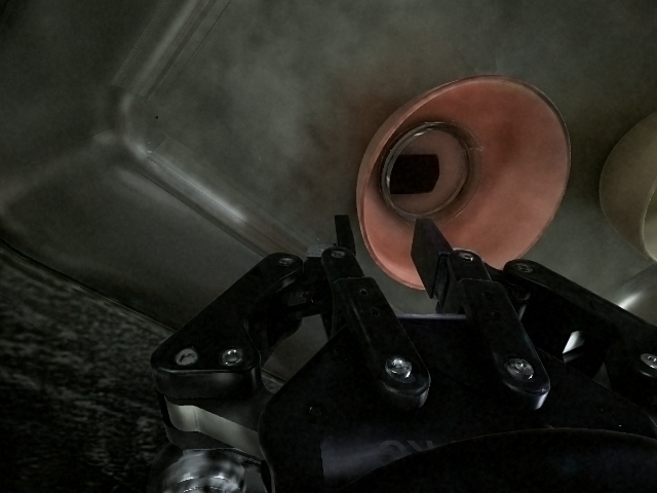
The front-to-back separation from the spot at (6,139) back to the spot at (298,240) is 169 mm.
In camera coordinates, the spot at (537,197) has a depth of 265 mm.
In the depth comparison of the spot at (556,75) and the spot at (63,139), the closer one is the spot at (63,139).
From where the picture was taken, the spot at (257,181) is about 276 mm away.
